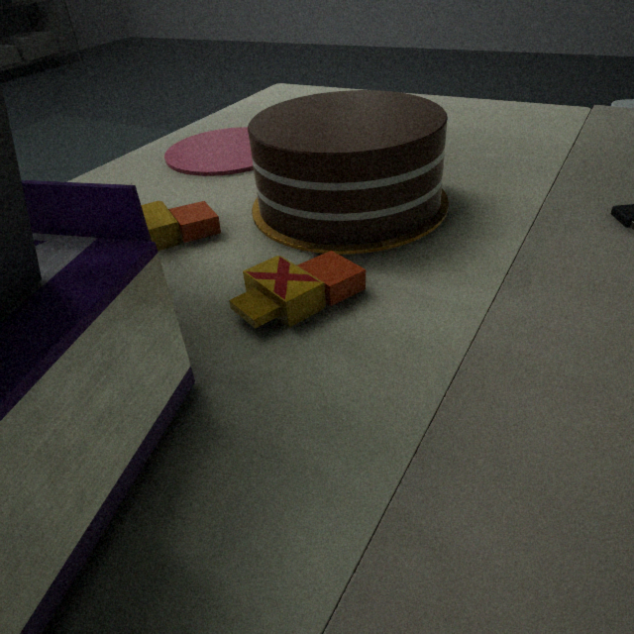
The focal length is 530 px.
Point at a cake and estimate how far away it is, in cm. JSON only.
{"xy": [386, 180], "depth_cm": 33.1}
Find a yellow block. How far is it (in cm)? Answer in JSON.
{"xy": [284, 291], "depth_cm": 29.3}
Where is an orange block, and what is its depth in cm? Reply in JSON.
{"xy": [338, 269], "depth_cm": 31.2}
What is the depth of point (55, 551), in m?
0.176
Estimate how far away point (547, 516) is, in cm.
19.5
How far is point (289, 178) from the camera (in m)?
0.340
